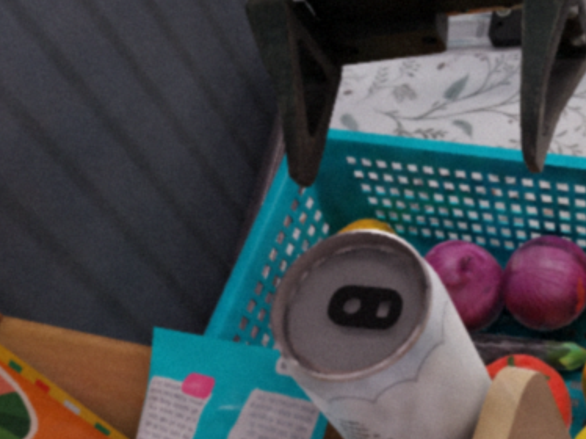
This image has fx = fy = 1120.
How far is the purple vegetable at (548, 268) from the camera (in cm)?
84.6
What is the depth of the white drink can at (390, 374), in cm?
37.3
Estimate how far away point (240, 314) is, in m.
0.833
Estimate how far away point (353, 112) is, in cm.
104.5
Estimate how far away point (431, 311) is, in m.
0.351
